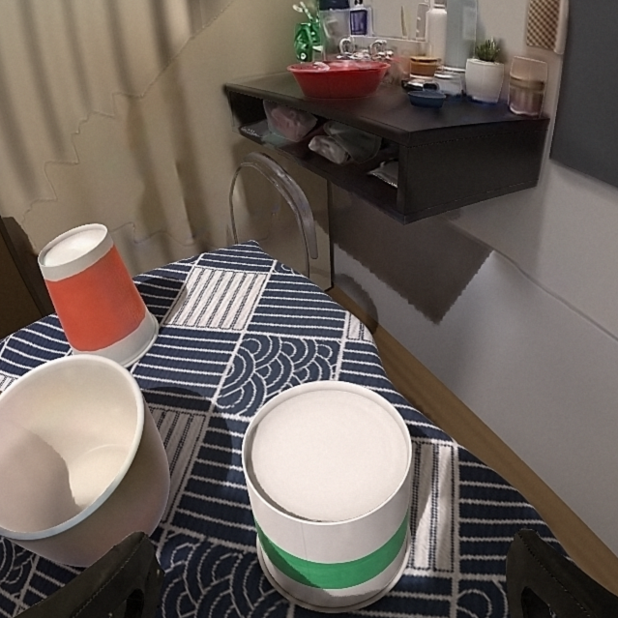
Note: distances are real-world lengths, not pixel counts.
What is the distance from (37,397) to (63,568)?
0.318 ft

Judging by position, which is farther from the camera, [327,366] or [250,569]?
[327,366]

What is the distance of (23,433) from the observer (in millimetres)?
195

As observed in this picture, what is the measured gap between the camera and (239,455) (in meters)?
0.23

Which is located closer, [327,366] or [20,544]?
[20,544]

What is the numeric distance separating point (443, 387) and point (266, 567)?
1.10 meters

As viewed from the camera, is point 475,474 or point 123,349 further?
point 123,349

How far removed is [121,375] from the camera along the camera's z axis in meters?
0.19

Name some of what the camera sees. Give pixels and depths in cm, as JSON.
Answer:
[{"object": "red paper cup", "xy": [116, 315], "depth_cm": 27.2}, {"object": "ceramic mug", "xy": [99, 451], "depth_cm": 22.7}, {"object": "white paper cup", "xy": [312, 476], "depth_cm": 12.4}]

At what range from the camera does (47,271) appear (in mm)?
238

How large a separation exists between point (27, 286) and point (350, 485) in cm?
102.3

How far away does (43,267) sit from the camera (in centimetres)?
23.9

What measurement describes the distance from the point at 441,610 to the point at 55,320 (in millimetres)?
365

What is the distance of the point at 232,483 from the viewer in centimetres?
21.5

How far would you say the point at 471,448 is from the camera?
1017 millimetres

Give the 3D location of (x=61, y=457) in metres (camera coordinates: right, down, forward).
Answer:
(-0.154, 0.088, 0.216)

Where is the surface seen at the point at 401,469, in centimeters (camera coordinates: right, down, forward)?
(2.9, 5.0, 12.3)

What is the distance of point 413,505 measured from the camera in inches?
7.72
